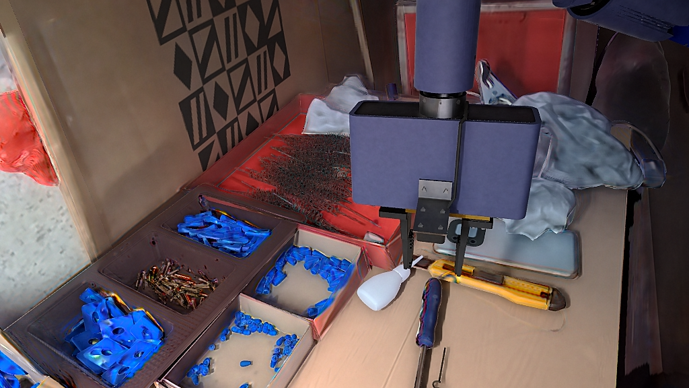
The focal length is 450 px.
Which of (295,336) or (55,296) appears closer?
(295,336)

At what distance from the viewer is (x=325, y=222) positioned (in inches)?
24.18

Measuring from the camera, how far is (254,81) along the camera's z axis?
30.29 inches

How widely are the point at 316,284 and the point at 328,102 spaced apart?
35.6 cm

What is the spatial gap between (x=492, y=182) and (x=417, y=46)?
0.401 feet

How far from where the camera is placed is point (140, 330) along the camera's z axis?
48.0cm

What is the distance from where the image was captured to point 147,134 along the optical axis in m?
0.580

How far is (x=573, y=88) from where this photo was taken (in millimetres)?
975

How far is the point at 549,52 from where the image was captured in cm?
87.2

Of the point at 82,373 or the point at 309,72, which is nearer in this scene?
the point at 82,373

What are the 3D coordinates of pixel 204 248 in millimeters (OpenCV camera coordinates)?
(-172, 67, 551)

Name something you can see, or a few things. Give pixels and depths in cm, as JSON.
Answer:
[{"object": "blue-handled screwdriver", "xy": [427, 327], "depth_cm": 45.7}, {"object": "blue plastic fittings", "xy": [219, 235], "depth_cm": 60.0}, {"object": "cardboard tray", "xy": [286, 281], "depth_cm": 54.6}]

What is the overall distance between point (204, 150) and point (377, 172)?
1.302 ft

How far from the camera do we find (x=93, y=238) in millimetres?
542

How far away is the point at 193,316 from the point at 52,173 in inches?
8.21

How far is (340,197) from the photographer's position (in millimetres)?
656

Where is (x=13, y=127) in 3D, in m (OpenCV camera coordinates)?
(-0.310, -0.062, 0.419)

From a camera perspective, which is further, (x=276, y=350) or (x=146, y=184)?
(x=146, y=184)
